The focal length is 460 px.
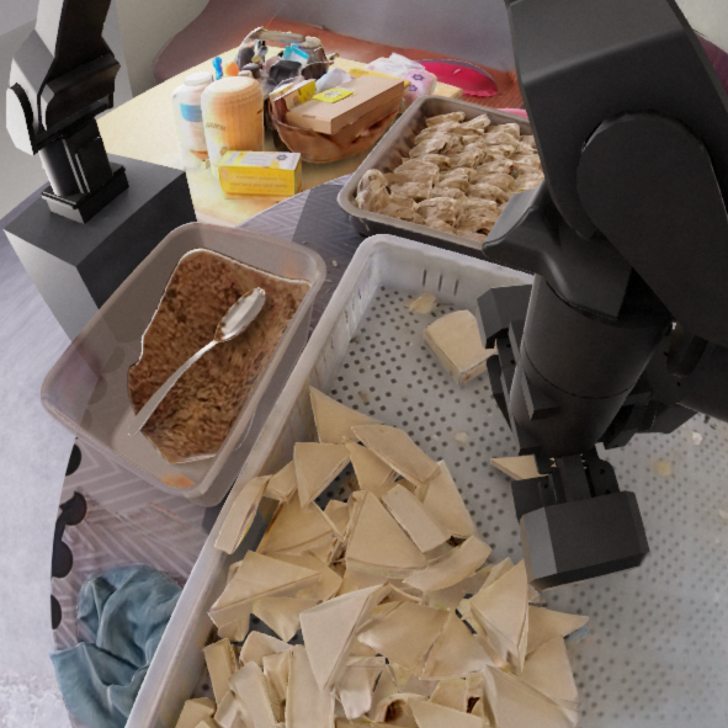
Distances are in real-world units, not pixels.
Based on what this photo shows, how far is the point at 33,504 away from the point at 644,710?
125.5 centimetres

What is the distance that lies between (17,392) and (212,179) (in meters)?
0.919

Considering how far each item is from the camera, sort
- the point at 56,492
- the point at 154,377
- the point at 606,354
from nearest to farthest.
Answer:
the point at 606,354, the point at 154,377, the point at 56,492

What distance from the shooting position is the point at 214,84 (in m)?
0.657

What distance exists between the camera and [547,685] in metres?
0.202

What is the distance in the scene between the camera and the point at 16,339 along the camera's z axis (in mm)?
1193

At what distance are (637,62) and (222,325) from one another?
333 mm

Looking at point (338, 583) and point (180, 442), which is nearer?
point (338, 583)

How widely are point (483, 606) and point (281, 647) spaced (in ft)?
0.398

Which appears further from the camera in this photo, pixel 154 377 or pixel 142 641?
pixel 154 377

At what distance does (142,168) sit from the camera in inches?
15.06

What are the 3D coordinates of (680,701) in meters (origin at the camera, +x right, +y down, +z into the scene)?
(0.221, 0.255, 0.210)

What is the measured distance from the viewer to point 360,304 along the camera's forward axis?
1.298 feet

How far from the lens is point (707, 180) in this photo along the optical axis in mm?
75

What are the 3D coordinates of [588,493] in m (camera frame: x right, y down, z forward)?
(0.110, 0.066, 0.202)

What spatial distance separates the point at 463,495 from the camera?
0.313 metres

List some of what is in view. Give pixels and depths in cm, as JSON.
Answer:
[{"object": "brown cardboard box", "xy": [361, 102], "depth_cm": 69.9}, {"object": "plastic stuffing box", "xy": [95, 365], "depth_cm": 30.3}]

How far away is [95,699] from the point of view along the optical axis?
21.3 cm
